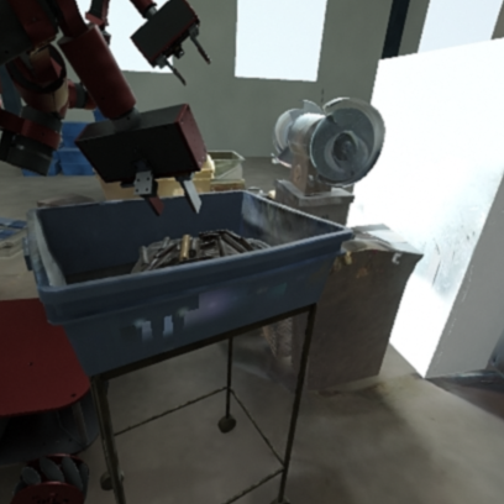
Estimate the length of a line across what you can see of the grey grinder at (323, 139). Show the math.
Real size ~ 18.3 cm
Edges: (323, 116), (323, 176)
Size in pixels = 176 - 116 = 60 px
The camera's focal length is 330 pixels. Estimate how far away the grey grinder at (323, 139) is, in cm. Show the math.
Depth = focal length * real size / size in pixels = 330 * 18.3 / 60 = 100.7 cm
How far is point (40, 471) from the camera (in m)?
0.87
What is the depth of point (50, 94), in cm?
44.7
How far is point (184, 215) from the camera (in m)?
0.74
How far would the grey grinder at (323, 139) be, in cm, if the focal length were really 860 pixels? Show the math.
Depth = focal length * real size / size in pixels = 860 * 18.3 / 60 = 262.3 cm
